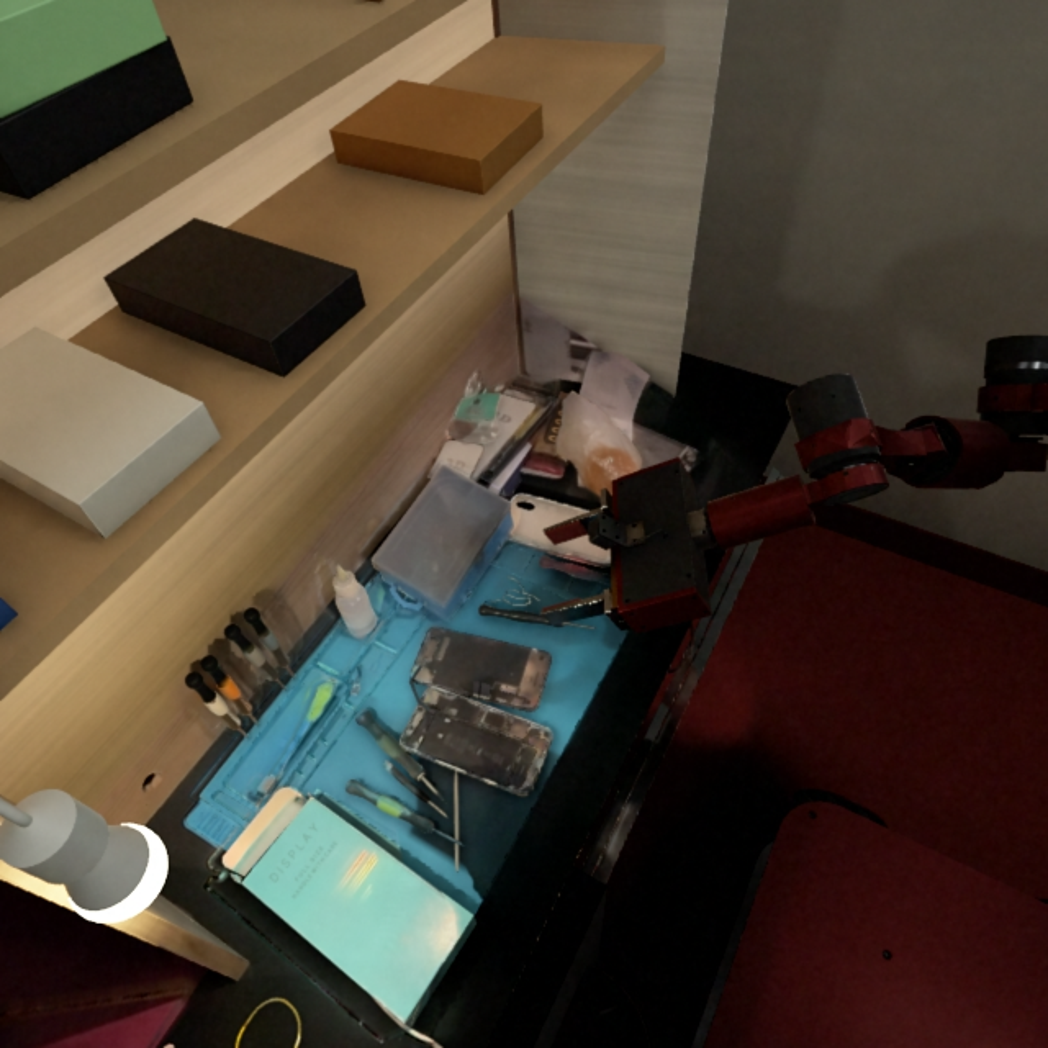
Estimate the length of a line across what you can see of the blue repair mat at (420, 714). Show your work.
Real size ≈ 31.4 cm
Edges: (309, 655), (546, 782)
Size in the image = sqrt((546 - 309)^2 + (782 - 655)^2) = 269 px
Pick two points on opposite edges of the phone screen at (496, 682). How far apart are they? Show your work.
Real size ≈ 15.4 cm
Edges: (413, 664), (541, 693)
Size in the image = sqrt((541 - 413)^2 + (693 - 664)^2) = 131 px
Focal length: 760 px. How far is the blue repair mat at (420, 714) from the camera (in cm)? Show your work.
Depth = focal length * real size / size in the image = 760 * 31.4 / 269 = 88.7 cm
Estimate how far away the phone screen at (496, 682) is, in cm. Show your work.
Depth = focal length * real size / size in the image = 760 * 15.4 / 131 = 89.3 cm
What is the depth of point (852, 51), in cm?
117.0
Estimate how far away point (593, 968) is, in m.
1.142
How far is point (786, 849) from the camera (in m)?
1.134
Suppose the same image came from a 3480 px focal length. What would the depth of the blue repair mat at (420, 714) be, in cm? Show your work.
Depth = focal length * real size / size in the image = 3480 * 31.4 / 269 = 406.2 cm
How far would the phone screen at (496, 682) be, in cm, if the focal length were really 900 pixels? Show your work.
Depth = focal length * real size / size in the image = 900 * 15.4 / 131 = 105.8 cm
